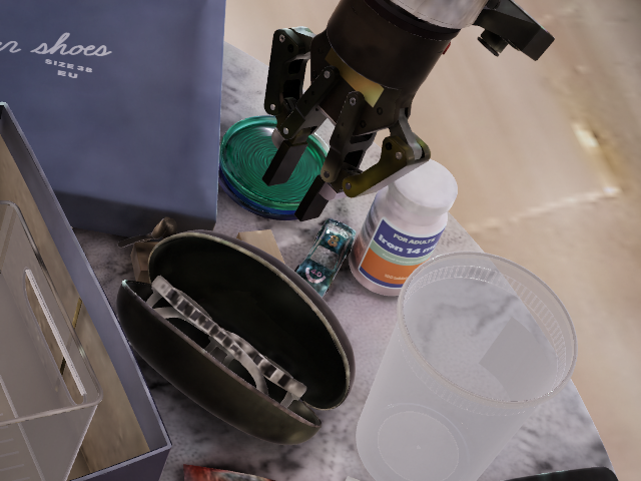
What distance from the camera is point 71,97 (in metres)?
1.237

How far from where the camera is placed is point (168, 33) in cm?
131.0

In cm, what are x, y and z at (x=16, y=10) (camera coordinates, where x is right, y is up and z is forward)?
(-22.3, 16.8, 127.9)

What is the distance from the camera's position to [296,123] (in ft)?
3.818

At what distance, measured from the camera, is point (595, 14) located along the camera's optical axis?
2.773 metres

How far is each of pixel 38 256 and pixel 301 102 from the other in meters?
0.231

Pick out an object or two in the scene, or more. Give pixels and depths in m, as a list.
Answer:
- translucent plastic deli cup (469,359): 1.157 m

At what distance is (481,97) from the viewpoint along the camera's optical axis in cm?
256.5

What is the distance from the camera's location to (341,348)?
43.76 inches

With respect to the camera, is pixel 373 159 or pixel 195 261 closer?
pixel 195 261

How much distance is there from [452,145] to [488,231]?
0.159m

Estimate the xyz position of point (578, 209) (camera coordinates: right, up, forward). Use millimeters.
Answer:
(365, 43, 2469)

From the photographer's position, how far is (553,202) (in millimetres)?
2464

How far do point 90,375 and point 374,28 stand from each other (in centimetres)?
28.5

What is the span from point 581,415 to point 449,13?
1.055 ft

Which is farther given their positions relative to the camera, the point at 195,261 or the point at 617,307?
the point at 617,307

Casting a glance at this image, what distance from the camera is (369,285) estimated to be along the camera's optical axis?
4.048ft

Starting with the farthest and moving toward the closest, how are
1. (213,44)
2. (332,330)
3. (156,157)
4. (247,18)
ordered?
1. (247,18)
2. (213,44)
3. (156,157)
4. (332,330)
